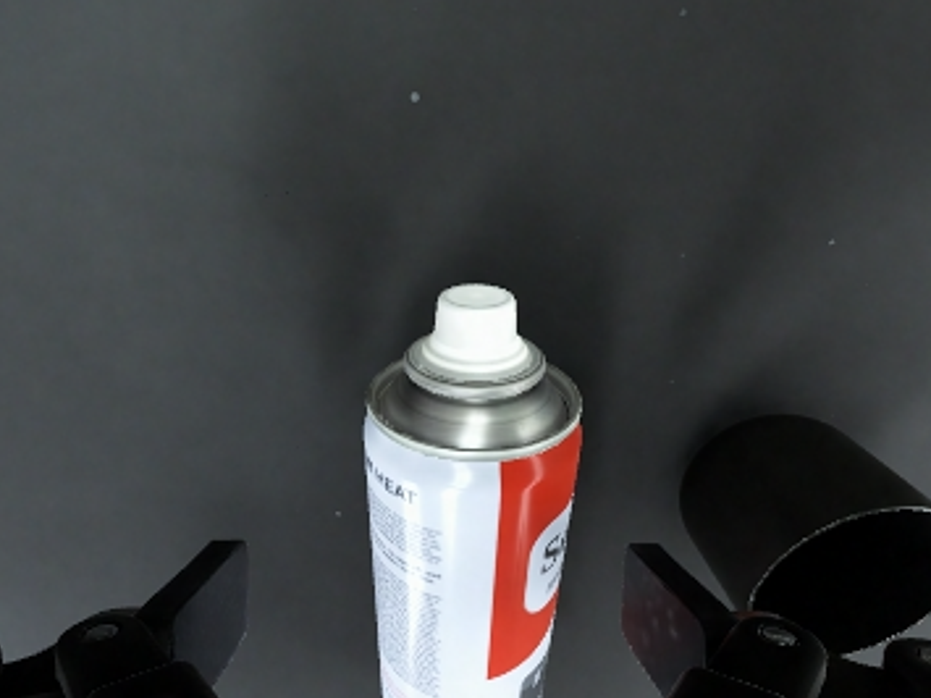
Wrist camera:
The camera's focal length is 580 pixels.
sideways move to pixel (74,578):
Left: 12 cm.
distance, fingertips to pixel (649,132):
11 cm.
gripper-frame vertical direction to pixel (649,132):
Up.
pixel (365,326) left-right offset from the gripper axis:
Left: 2 cm.
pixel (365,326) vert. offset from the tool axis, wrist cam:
Up: 6 cm.
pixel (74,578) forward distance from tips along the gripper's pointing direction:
5 cm.
